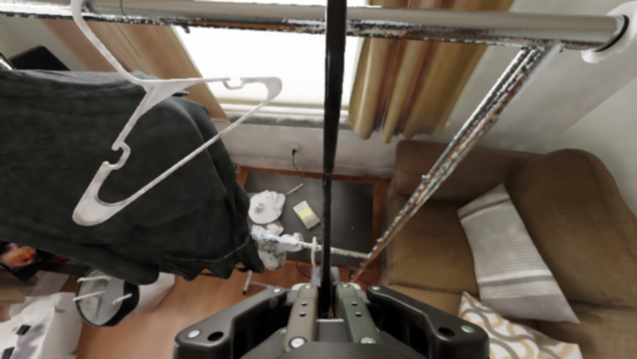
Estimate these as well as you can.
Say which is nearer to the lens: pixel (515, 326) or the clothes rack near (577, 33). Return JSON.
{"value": "clothes rack near (577, 33)"}
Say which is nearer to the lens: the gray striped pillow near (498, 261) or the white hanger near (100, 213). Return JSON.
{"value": "white hanger"}
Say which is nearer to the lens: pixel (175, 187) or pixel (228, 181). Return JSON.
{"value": "pixel (175, 187)"}
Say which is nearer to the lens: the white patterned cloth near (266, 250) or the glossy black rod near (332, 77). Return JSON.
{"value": "glossy black rod"}
